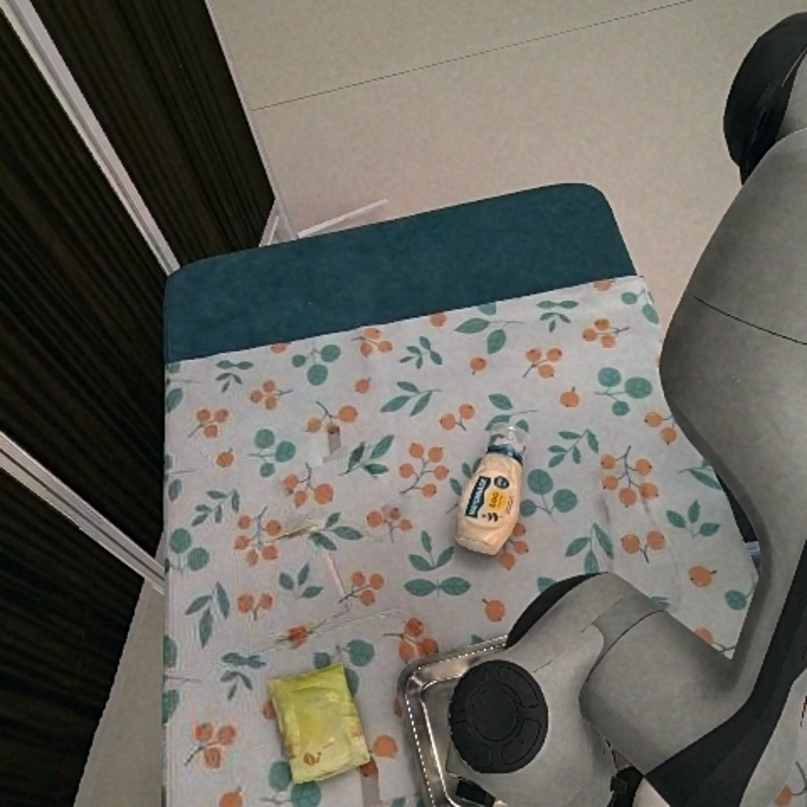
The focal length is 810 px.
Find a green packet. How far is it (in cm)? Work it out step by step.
Position in the image: (315, 730)
Endpoints: (306, 674), (332, 775)
Size in pixels = √((332 − 306)² + (775 − 674)²) = 104 px
Actual size ≈ 11.4 cm
Distance = focal length × actual size ÷ size in pixels = 810 × 11.4 ÷ 104 = 88.8 cm
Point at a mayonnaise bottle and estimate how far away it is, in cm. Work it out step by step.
Position in the image: (493, 516)
Endpoints: (474, 551), (508, 448)
Size in pixels = √((508 − 474)² + (551 − 448)²) = 108 px
Actual size ≈ 13.4 cm
Distance = focal length × actual size ÷ size in pixels = 810 × 13.4 ÷ 108 = 100.5 cm
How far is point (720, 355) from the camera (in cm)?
45.4
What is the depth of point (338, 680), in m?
0.943
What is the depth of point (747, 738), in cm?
47.2
